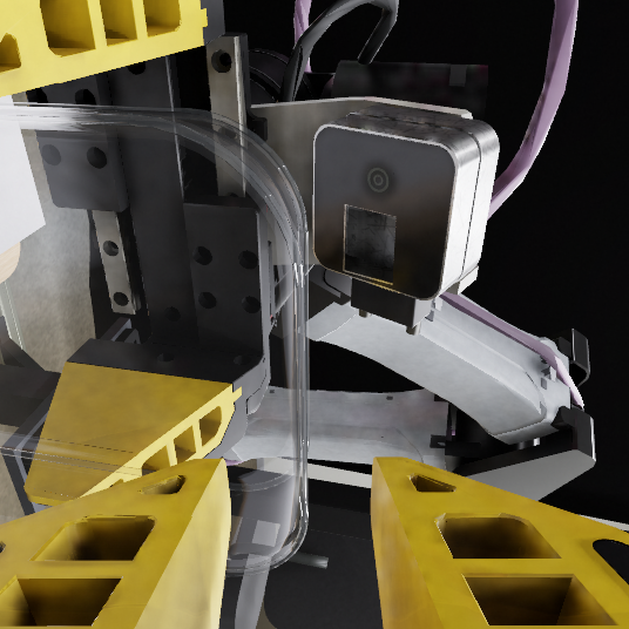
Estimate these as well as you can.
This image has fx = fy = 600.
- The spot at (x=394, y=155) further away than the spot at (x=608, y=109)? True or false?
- False
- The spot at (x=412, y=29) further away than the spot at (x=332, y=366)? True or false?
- False
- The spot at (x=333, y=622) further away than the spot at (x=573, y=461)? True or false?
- True
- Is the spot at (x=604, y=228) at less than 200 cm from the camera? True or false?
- True
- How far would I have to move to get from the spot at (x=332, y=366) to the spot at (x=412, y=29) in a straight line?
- About 69.6 cm
